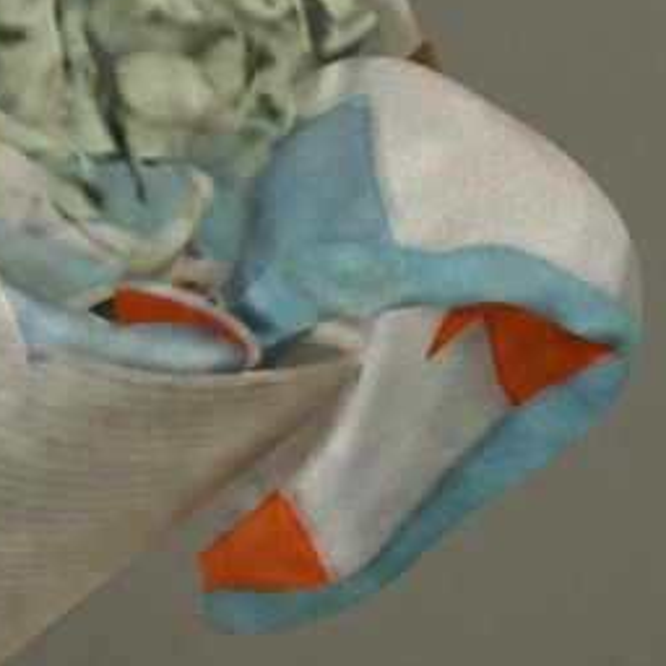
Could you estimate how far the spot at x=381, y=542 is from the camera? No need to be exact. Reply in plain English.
Around 2.6 m.
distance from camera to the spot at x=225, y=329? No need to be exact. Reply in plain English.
Close to 2.5 m.
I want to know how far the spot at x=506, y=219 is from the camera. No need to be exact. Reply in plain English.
About 2.5 m from the camera.
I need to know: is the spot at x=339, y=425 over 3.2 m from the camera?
no
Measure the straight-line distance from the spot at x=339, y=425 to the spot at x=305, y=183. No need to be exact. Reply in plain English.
They're about 0.1 m apart.
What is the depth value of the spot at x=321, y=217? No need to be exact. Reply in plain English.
Roughly 2.5 m from the viewpoint.
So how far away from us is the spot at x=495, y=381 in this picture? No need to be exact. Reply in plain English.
It's 2.6 m away.
